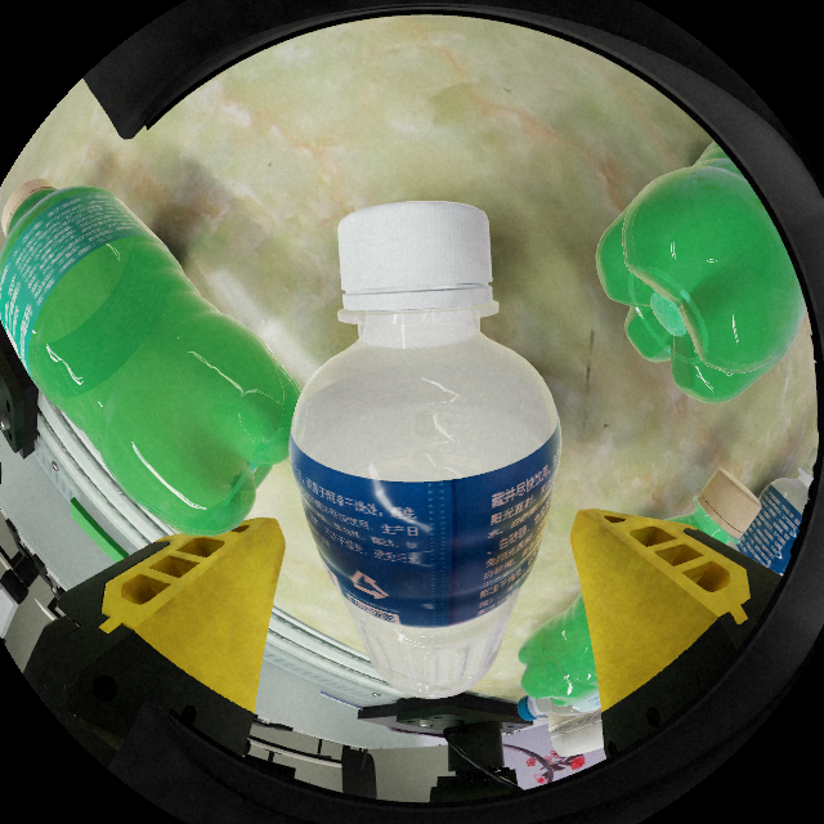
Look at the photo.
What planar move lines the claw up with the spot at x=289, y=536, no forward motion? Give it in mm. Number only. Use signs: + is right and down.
-64, 39
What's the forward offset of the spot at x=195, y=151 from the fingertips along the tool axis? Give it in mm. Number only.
35
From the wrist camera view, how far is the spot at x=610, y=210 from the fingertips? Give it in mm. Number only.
122
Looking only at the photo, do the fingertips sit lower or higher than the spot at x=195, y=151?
lower
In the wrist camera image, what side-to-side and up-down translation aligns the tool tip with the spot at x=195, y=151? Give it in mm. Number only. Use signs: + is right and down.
-84, -129
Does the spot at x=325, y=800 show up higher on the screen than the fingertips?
no
